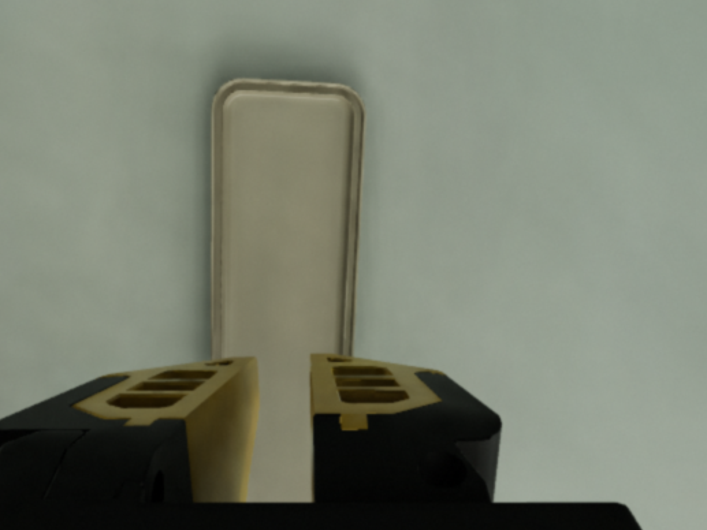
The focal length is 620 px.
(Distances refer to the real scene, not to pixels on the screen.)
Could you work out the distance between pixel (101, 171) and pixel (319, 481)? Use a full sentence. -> Going straight from pixel (101, 171) to pixel (319, 481) covers 18.2 cm.
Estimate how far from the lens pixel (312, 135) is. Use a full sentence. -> Pixel (312, 135) appears at a camera distance of 22.4 cm.
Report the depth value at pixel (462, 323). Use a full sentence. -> In this image, the depth of pixel (462, 323) is roughly 25.0 cm.
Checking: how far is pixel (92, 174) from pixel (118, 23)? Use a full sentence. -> The Euclidean distance from pixel (92, 174) to pixel (118, 23) measures 5.4 cm.
